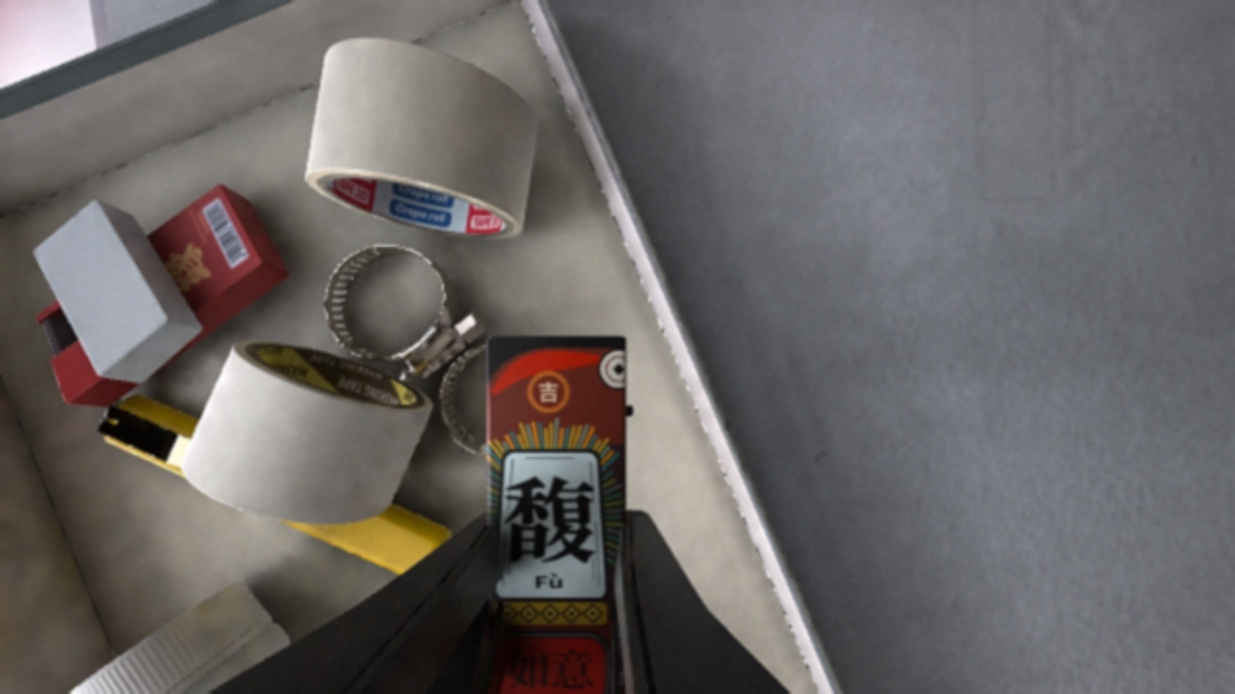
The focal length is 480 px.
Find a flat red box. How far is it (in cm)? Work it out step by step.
Position in the image: (224, 259)
Edge pixels: (159, 227), (227, 321)
Size in the image = √((227 − 159)² + (321 − 227)²) = 116 px
Physical size ≈ 3.5 cm
Depth = focal length × physical size ÷ size in the image = 480 × 3.5 ÷ 116 = 14.5 cm
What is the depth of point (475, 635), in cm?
7.7
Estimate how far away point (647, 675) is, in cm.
4.4
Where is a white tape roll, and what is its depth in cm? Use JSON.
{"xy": [301, 413], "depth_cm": 10.8}
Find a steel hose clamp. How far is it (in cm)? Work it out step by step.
Position in the image: (421, 363)
Edge pixels: (351, 254), (439, 366)
Size in the image = √((439 − 351)² + (366 − 254)²) = 142 px
Physical size ≈ 4.3 cm
Depth = focal length × physical size ÷ size in the image = 480 × 4.3 ÷ 142 = 14.5 cm
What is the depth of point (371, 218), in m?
0.16
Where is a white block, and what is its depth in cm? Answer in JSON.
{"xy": [137, 315], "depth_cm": 12.7}
